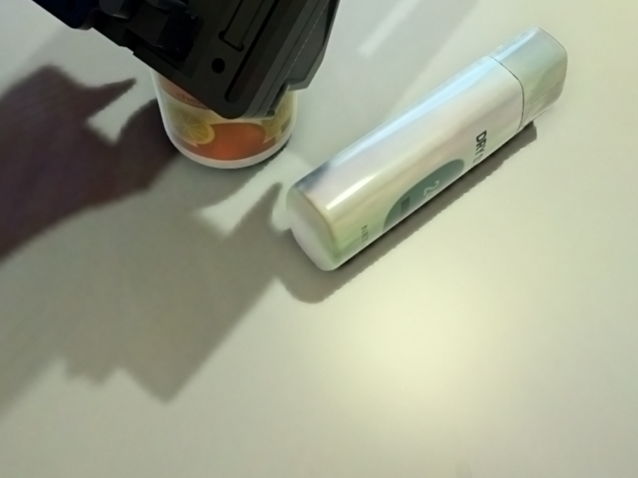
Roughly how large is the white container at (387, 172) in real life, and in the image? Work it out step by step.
Real size ≈ 10.0 cm
Opposite edges: (295, 239), (516, 78)
Apparent size = sqrt((516 - 295)^2 + (239 - 78)^2) = 273 px
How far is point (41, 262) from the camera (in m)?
0.247
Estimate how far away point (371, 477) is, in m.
0.216
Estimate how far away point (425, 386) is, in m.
0.232
